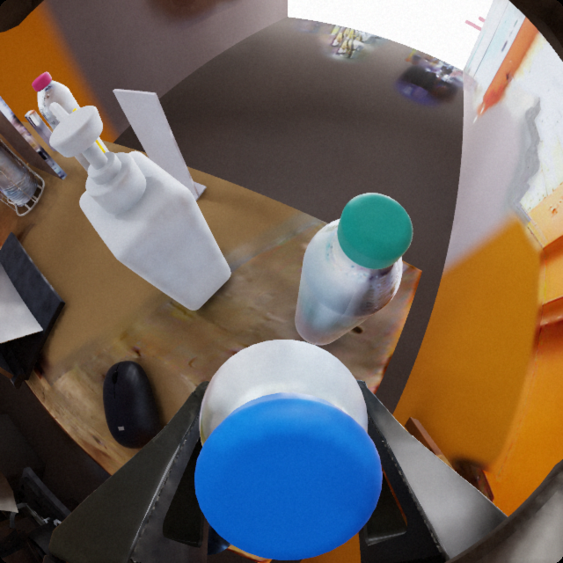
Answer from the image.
How far does the black mouse at (139, 426) lie from the point of view of this shot (centimetres)? About 20.8 cm from the camera.
Estimate, in the real 3D scene, the distance from pixel (377, 289) to the white pump bottle at (194, 273). Answer in centimetres. Around 14.9 cm, point to point.
distance from pixel (306, 368) to the white sign stand at (171, 158) (centimetres)? approx 27.9 cm
